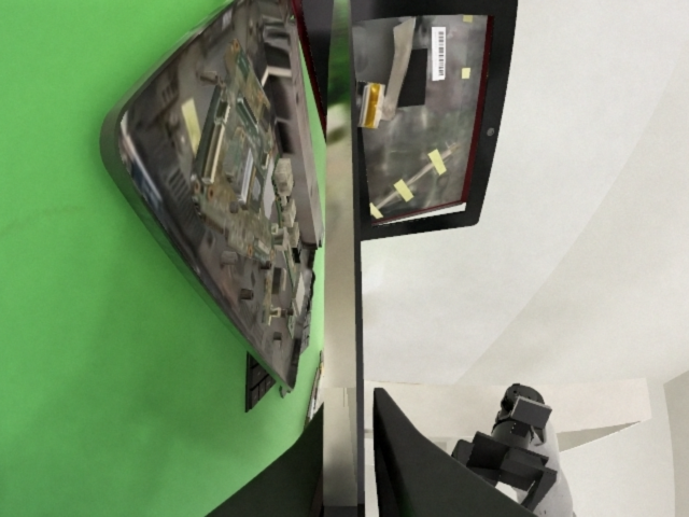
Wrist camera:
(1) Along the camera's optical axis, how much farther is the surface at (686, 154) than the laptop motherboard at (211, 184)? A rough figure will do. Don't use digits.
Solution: twenty-five centimetres
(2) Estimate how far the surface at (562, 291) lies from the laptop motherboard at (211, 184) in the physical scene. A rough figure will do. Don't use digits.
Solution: eighty-eight centimetres
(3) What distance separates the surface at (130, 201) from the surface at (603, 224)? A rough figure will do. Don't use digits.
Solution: seventy-five centimetres
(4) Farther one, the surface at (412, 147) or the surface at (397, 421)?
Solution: the surface at (412, 147)
